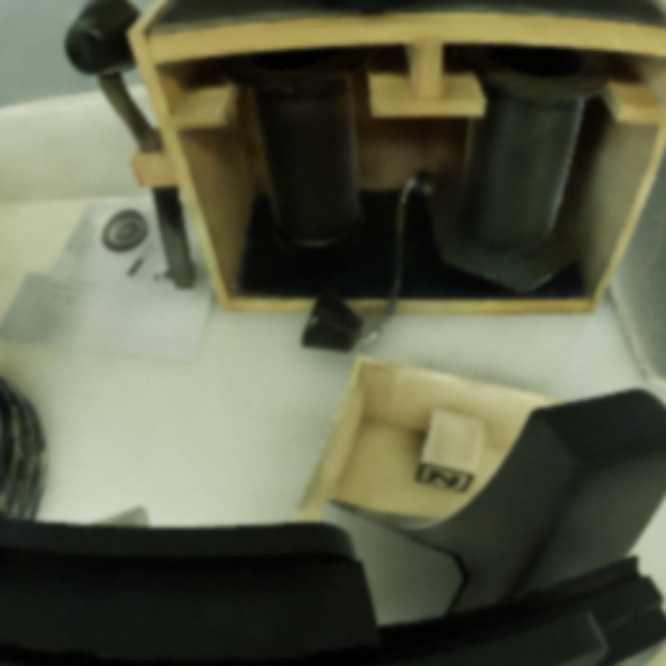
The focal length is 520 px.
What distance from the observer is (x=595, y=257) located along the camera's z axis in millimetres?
306

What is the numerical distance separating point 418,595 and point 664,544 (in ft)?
0.810

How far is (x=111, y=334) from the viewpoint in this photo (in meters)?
0.337

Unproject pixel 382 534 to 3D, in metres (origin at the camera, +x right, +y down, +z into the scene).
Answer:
(0.012, 0.041, 0.103)

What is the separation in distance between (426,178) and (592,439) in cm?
30.9

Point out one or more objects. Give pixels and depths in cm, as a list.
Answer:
- black coffee scoop (98, 24): 18.7 cm
- letter cube (462, 459): 24.6 cm

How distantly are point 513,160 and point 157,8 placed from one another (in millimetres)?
192

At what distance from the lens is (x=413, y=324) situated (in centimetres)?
33.4

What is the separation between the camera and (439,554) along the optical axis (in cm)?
7.7

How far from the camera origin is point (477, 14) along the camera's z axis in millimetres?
176

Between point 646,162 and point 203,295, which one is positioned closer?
point 646,162

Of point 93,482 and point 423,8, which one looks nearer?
point 423,8

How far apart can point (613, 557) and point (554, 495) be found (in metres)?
0.022

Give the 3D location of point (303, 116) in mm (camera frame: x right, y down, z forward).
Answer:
(-12, -108, 246)

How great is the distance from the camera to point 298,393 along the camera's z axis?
0.310 metres

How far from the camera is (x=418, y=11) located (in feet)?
0.581

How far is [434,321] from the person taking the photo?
335 millimetres
